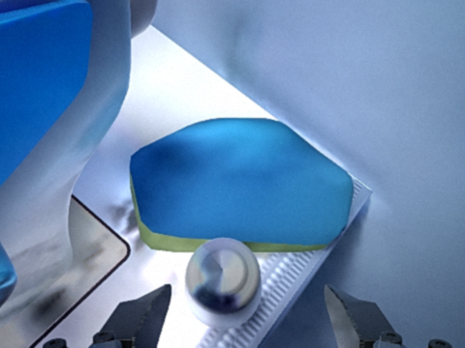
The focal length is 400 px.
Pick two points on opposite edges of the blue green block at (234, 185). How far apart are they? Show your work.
Physical span ≈ 19.6 cm
Endpoints: (130, 185), (353, 185)
Span in pixels = 353 − 130 = 223 px
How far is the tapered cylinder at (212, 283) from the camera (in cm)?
24.7
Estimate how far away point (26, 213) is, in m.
0.220
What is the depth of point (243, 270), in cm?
23.7
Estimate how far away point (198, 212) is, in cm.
30.9
